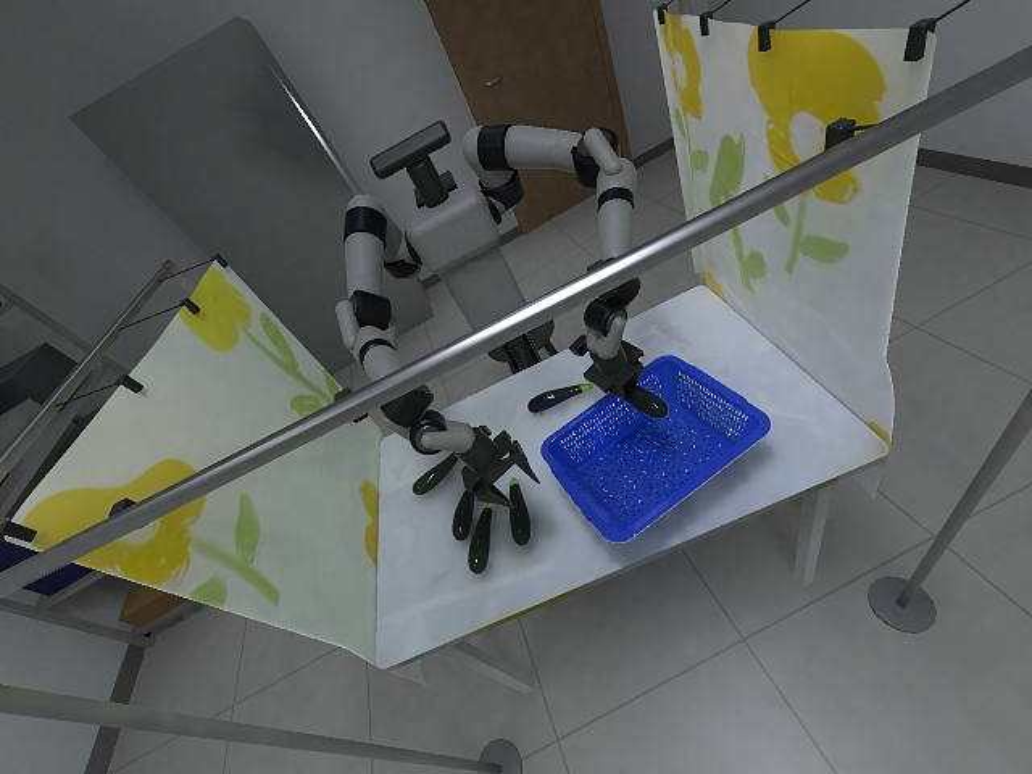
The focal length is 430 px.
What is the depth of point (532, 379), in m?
1.226
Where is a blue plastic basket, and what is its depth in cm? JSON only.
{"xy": [566, 466], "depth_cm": 94.2}
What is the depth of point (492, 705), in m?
1.389
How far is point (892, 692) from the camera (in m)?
1.070
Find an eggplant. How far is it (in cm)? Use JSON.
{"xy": [478, 550], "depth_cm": 89.1}
